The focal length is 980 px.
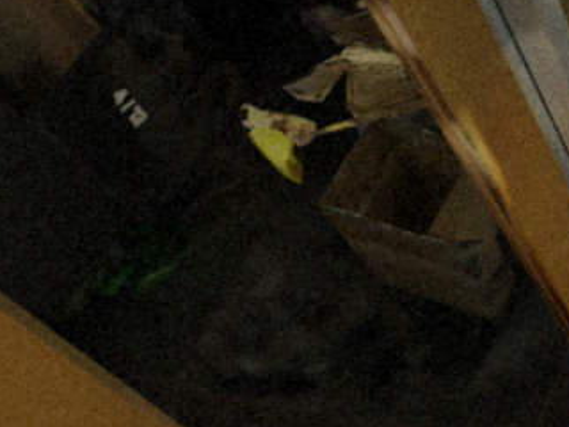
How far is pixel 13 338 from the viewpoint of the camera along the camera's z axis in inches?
39.88

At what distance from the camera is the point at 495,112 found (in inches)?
60.96

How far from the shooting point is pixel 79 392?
1.08 m

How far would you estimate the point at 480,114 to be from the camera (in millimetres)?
1520

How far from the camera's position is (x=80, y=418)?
1094mm

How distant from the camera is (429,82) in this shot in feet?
4.68

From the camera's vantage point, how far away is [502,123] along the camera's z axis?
1570mm

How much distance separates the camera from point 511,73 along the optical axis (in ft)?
5.11
